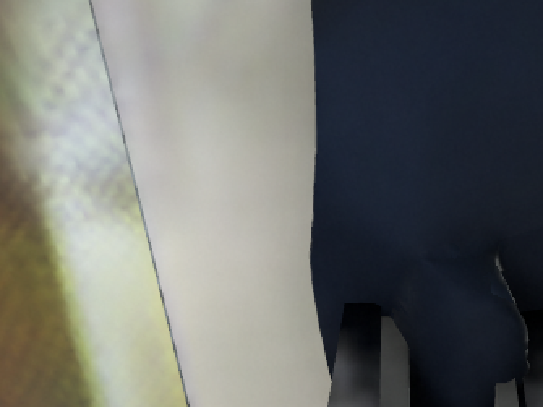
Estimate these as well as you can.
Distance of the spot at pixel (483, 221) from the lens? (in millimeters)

124 mm

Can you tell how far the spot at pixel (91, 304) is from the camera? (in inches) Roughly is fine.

7 in

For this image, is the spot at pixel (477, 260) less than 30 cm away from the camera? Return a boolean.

true

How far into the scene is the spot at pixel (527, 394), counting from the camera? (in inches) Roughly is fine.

5 in

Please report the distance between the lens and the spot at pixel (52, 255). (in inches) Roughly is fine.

7 in

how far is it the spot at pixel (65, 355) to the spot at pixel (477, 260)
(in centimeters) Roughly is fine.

8 cm

